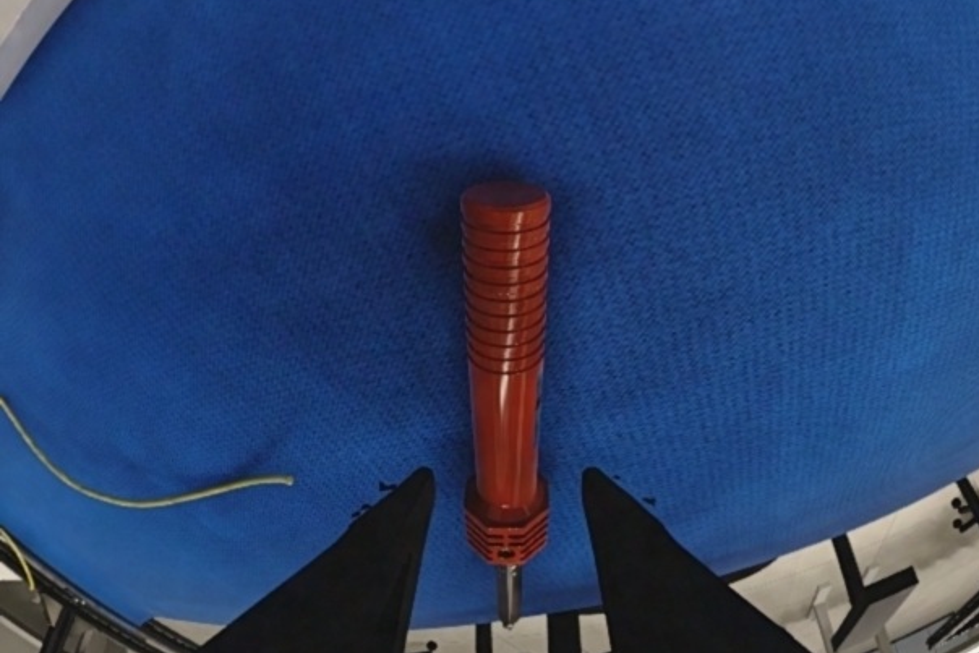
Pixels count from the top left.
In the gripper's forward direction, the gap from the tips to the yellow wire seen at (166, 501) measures 1 centimeter.
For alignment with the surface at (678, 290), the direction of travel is right.
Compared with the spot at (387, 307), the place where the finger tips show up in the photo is lower.
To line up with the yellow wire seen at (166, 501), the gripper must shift left.
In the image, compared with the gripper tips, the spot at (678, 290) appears higher.
